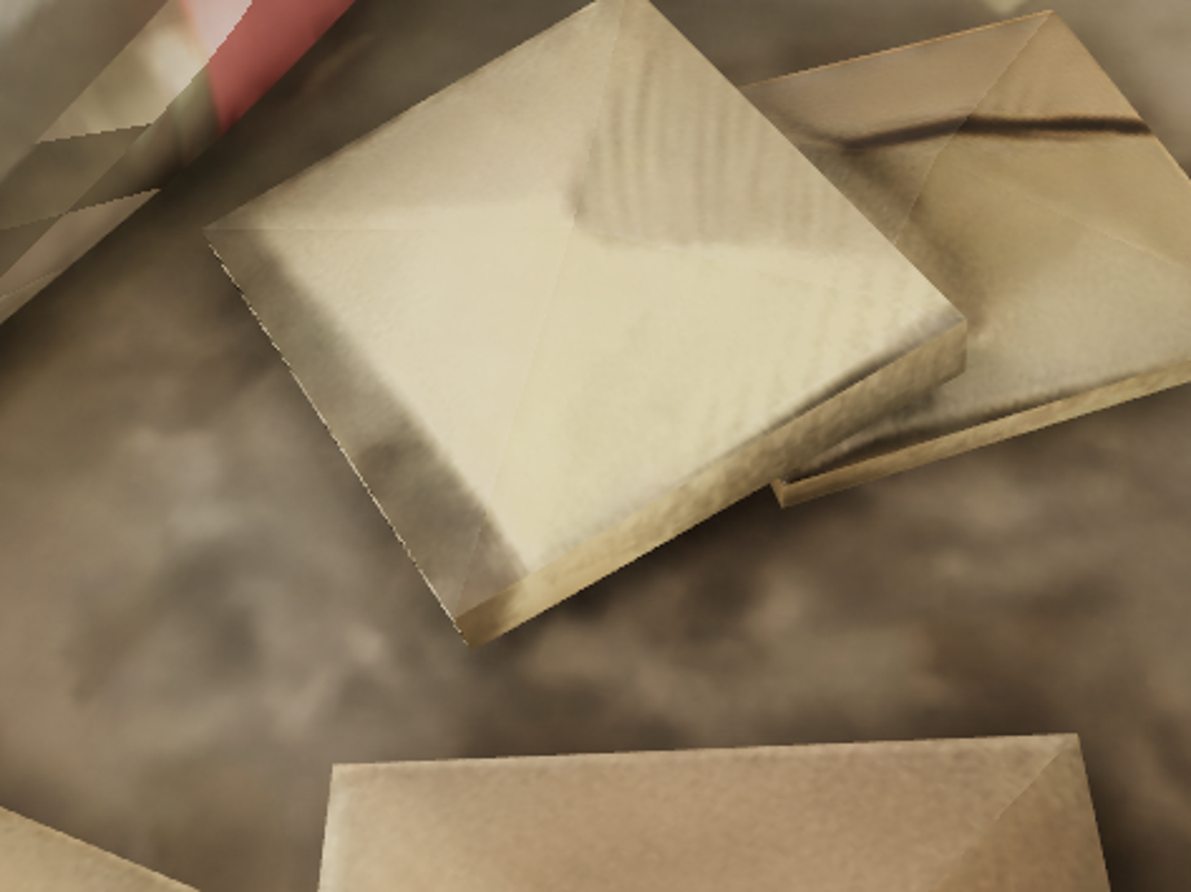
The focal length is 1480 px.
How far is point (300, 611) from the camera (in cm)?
15.8
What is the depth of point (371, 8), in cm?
22.3
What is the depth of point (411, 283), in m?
0.17
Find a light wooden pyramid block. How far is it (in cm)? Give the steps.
Position in the image: (610, 364)
Endpoints: (337, 442), (815, 166)
Span in pixels = √((815 − 337)² + (442 − 166)²) = 552 px
True span ≈ 6.3 cm
Depth = focal length × true span ÷ span in pixels = 1480 × 6.3 ÷ 552 = 16.9 cm
